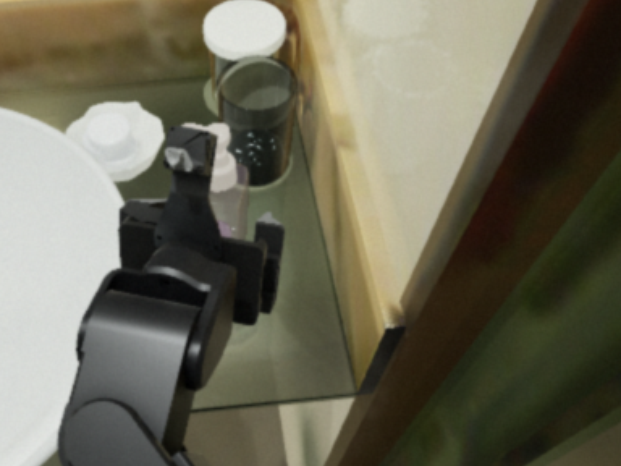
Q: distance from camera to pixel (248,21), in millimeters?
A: 629 mm
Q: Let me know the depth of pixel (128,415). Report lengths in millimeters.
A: 289 mm
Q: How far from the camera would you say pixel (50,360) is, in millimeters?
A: 546 mm
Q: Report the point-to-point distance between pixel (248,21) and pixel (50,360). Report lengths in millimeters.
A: 385 mm
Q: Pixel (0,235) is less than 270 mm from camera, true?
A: no
